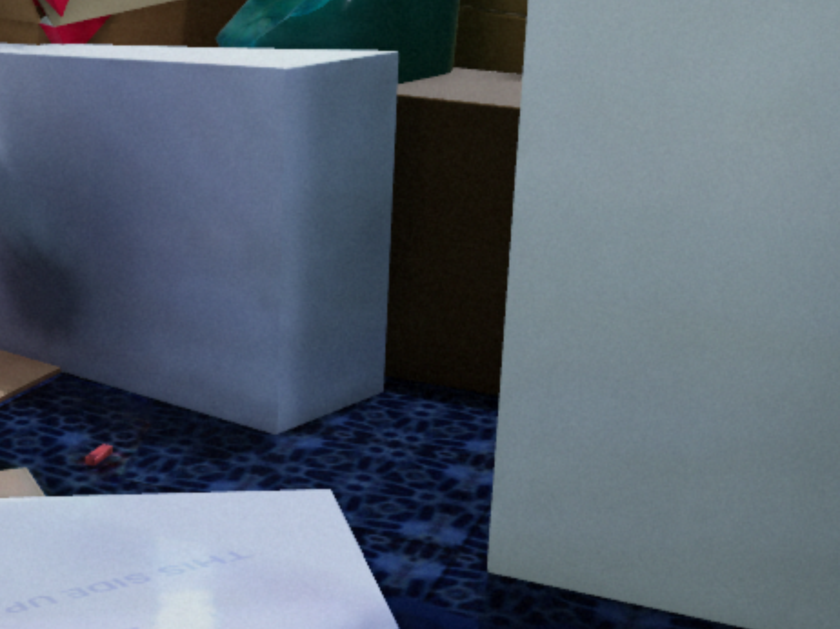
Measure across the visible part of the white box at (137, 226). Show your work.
Actual span ≈ 37.8 cm
Edge pixels: (134, 392), (142, 45)
Span in the image = √((142 − 134)² + (392 − 45)²) = 347 px
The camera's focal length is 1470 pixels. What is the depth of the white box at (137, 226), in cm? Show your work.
Depth = focal length × actual span ÷ span in the image = 1470 × 37.8 ÷ 347 = 160.1 cm
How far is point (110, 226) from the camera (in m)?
1.584
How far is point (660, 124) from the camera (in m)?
1.114
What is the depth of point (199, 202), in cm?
151.1
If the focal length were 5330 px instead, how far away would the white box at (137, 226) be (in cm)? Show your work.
Depth = focal length × actual span ÷ span in the image = 5330 × 37.8 ÷ 347 = 580.6 cm
